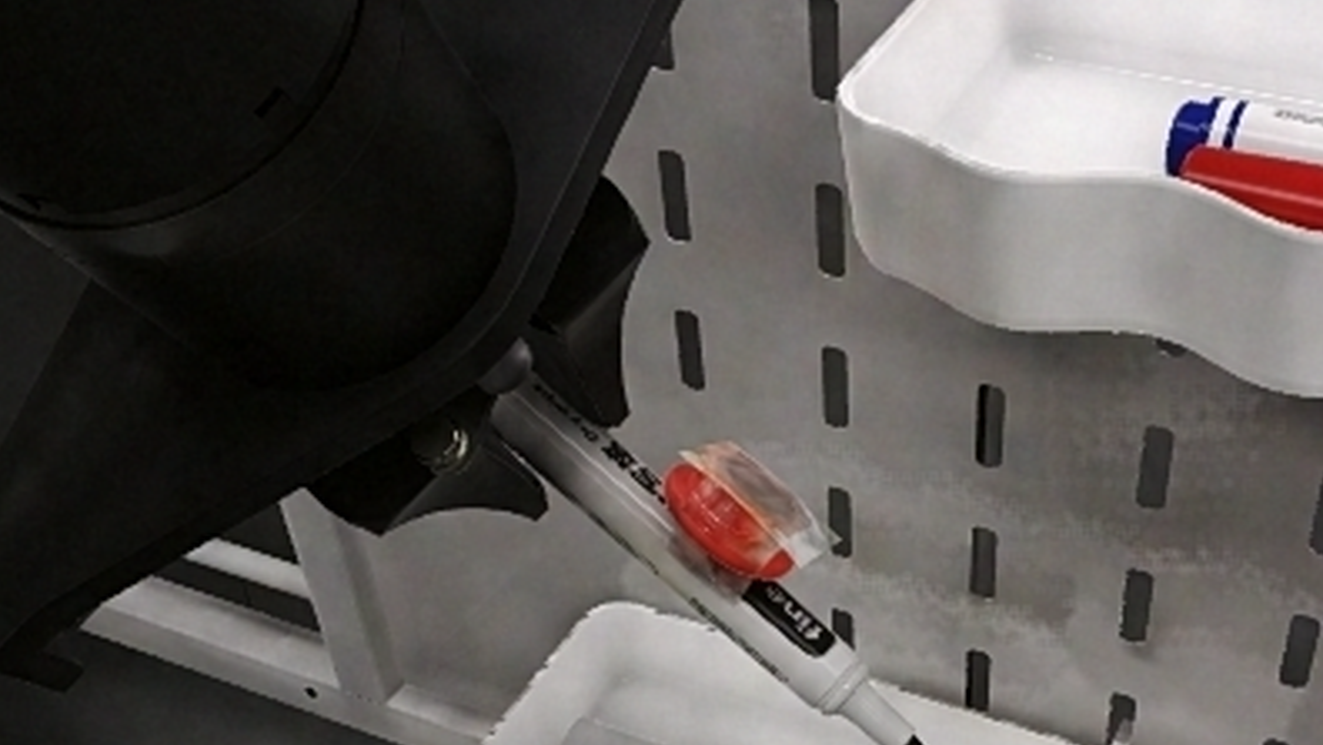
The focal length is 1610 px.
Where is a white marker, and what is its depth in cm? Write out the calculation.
Pixel: (719, 542)
Edges: (692, 607), (791, 491)
Size in the image = sqrt((791 - 692)^2 + (607 - 491)^2) = 153 px
Actual size: about 3.0 cm
Depth = focal length * actual size / size in the image = 1610 * 3.0 / 153 = 31.6 cm
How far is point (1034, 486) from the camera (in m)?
0.38
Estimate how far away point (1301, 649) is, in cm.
71.3
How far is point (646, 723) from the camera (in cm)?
47.2
